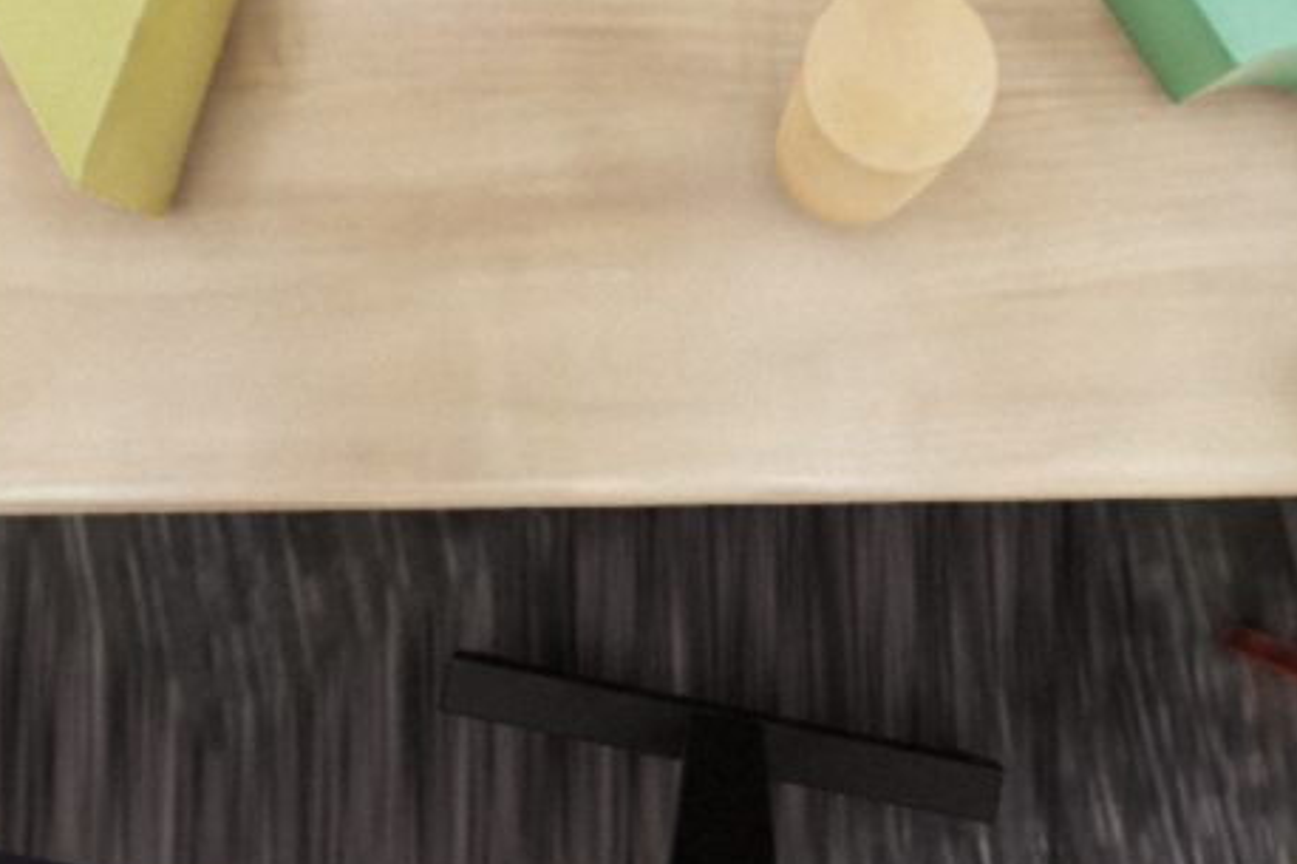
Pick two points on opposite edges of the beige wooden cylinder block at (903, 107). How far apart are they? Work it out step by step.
Physical size ~ 3.6 cm
Endpoints: (795, 76), (979, 130)
Size in pixels = sqrt((979 - 795)**2 + (130 - 76)**2) = 192 px
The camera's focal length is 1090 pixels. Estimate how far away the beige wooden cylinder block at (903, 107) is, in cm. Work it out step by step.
Distance = focal length * physical size / size in pixels = 1090 * 3.6 / 192 = 20.4 cm
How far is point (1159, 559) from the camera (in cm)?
127.1
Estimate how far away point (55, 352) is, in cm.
27.4
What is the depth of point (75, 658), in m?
1.21
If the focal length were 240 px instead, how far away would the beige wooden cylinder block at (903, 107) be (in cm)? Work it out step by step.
Distance = focal length * physical size / size in pixels = 240 * 3.6 / 192 = 4.5 cm
